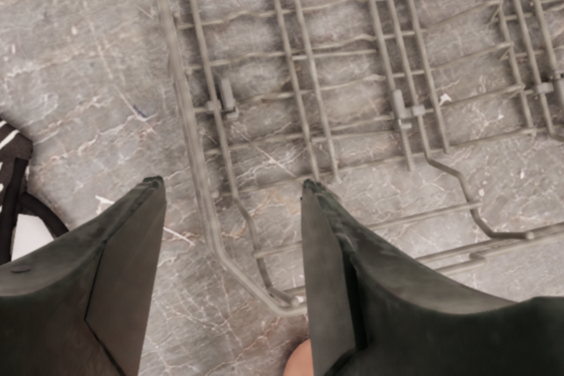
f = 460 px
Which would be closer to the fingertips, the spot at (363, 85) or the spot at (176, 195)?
The spot at (176, 195)
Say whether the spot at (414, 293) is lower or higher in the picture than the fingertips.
Lower
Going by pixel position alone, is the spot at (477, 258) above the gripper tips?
No
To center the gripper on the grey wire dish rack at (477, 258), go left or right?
Right
